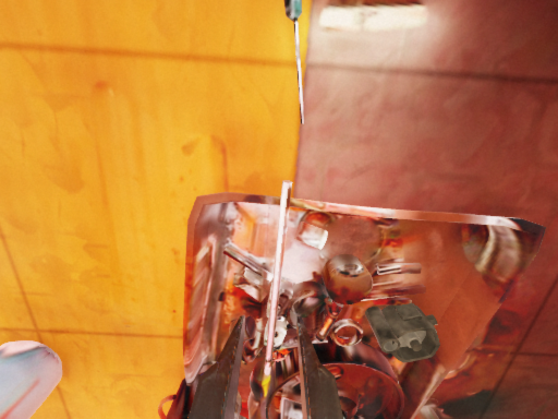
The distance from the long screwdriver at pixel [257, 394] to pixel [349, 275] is 16.5 centimeters.
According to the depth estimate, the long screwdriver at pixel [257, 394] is 23.6 centimeters from the camera.
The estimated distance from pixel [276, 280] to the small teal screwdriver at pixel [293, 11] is 19.9 centimeters.
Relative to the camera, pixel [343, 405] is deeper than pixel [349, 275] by 8.9 centimeters.
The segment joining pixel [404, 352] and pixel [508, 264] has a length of 12.4 centimeters.
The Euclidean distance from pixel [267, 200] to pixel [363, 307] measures 16.7 centimeters.
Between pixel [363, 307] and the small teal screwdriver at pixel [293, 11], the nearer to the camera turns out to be the small teal screwdriver at pixel [293, 11].
